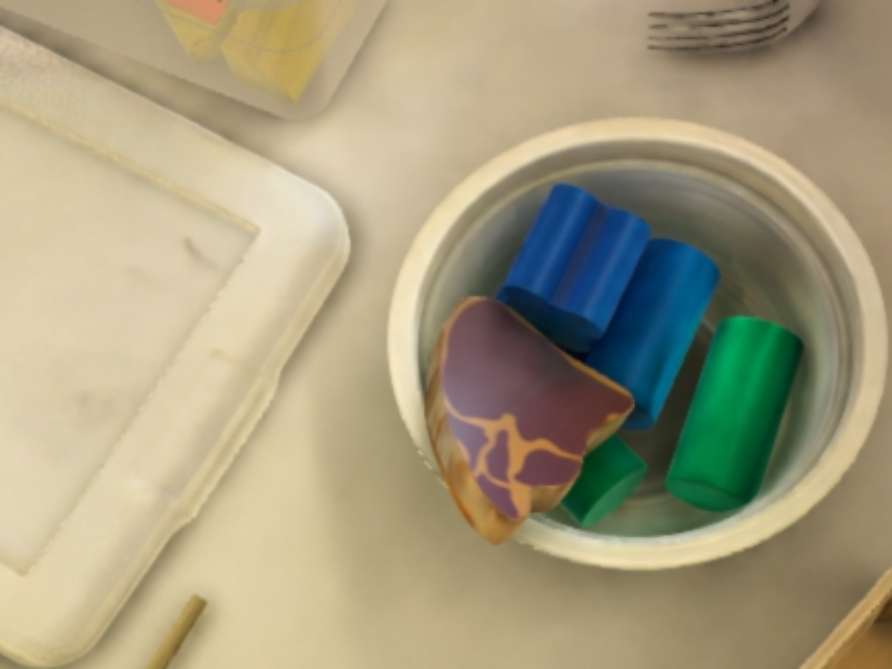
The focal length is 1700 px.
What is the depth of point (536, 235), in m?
0.549
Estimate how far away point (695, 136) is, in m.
0.559
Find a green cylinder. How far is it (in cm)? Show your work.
Position in the image: (738, 451)
Endpoints: (704, 510), (767, 321)
Apparent size = sqrt((767 - 704)^2 + (510 - 321)^2) = 199 px
Physical size ≈ 6.5 cm
Depth = focal length * physical size / apparent size = 1700 * 6.5 / 199 = 55.5 cm
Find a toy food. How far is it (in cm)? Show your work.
Position in the image: (538, 398)
Endpoints: (427, 368), (575, 479)
Apparent size = sqrt((575 - 427)^2 + (479 - 368)^2) = 185 px
Physical size ≈ 5.9 cm
Depth = focal length * physical size / apparent size = 1700 * 5.9 / 185 = 54.2 cm
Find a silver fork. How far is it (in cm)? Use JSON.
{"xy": [794, 17], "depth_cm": 62.7}
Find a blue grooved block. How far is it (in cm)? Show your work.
Position in the image: (594, 250)
Endpoints: (522, 243), (622, 292)
Apparent size = sqrt((622 - 522)^2 + (292 - 243)^2) = 111 px
Physical size ≈ 3.6 cm
Depth = focal length * physical size / apparent size = 1700 * 3.6 / 111 = 55.1 cm
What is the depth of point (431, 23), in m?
0.660
